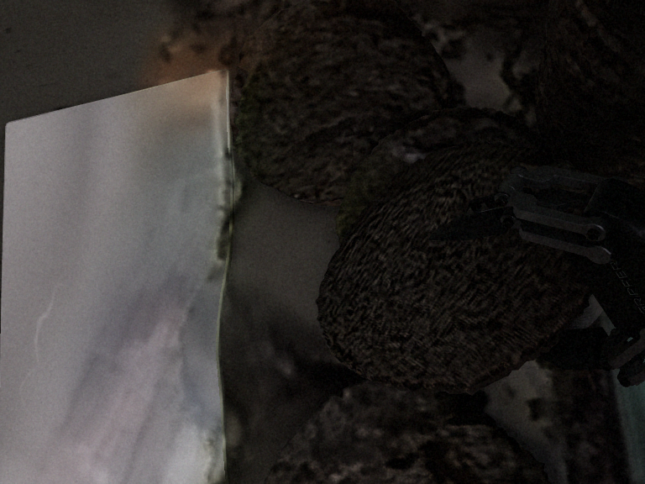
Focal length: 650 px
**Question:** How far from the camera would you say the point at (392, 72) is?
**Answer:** That's 58.8 centimetres.

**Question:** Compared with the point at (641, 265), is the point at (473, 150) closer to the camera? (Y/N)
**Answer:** N

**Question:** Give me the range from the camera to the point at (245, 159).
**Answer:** Around 59.5 centimetres.

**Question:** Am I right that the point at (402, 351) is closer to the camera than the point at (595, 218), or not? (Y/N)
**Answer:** N

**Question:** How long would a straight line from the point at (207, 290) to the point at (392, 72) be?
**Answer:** Best guess: 26.0 centimetres.

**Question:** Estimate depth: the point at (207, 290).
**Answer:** Around 59.4 centimetres.

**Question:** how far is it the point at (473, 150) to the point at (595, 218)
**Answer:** ~22.3 centimetres

